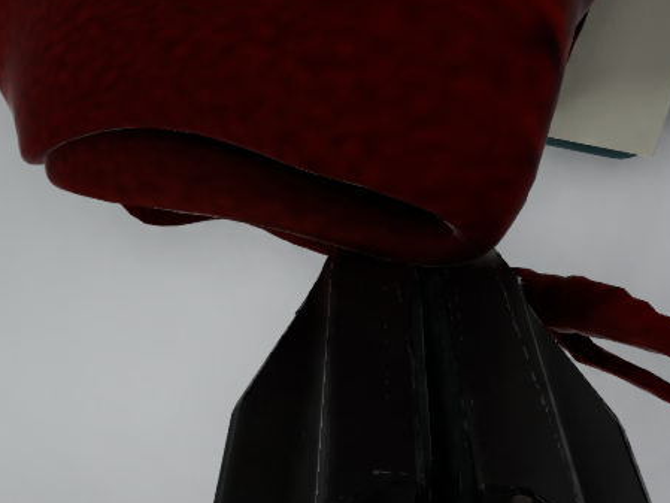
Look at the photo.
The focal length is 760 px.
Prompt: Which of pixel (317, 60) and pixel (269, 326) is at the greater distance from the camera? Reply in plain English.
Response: Between pixel (317, 60) and pixel (269, 326), the more distant from the lens is pixel (269, 326).

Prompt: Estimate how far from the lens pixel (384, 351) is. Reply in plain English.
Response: In this image, the depth of pixel (384, 351) is roughly 6.3 cm.

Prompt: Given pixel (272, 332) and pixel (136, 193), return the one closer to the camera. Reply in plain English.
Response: Between pixel (272, 332) and pixel (136, 193), the one more in the foreground is pixel (136, 193).

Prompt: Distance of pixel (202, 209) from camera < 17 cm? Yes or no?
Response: Yes.

